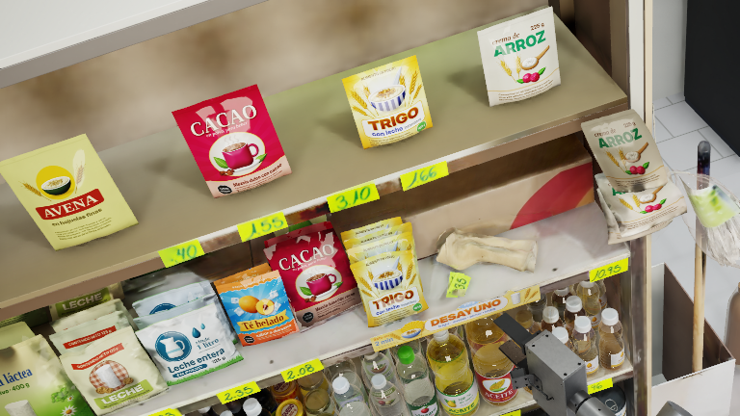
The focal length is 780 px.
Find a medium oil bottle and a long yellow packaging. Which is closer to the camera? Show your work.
Medium oil bottle: pixel (464, 389), depth ~ 149.3 cm
Long yellow packaging: pixel (403, 335), depth ~ 133.5 cm
Depths: 133.5 < 149.3
Closer to the camera: long yellow packaging
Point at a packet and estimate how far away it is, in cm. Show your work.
Location: (389, 112)
Edge pixels: (352, 115), (424, 92)
Size in the image = sqrt((424 - 352)**2 + (115 - 92)**2) = 76 px
Physical size ~ 10.9 cm
Distance = focal length * physical size / size in the image = 780 * 10.9 / 76 = 111.9 cm
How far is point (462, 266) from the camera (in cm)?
138.0
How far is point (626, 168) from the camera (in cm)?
111.7
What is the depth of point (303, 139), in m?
1.22
